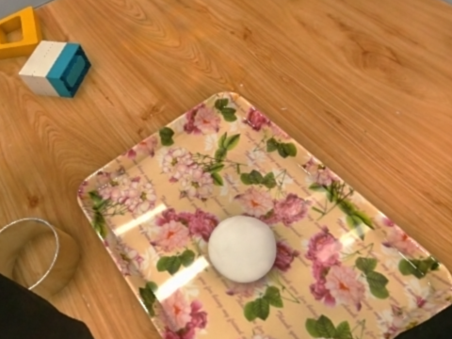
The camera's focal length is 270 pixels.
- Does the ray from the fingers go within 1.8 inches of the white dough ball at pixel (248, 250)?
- Yes
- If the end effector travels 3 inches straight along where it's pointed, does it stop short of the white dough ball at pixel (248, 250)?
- Yes
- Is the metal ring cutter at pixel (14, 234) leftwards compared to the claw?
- Yes
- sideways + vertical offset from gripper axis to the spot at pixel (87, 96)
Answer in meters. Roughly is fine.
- 0.17 meters to the left, then 0.17 meters up
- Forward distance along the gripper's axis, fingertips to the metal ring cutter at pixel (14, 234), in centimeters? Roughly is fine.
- 18 centimeters
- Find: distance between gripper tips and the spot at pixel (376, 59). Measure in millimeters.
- 402 millimeters
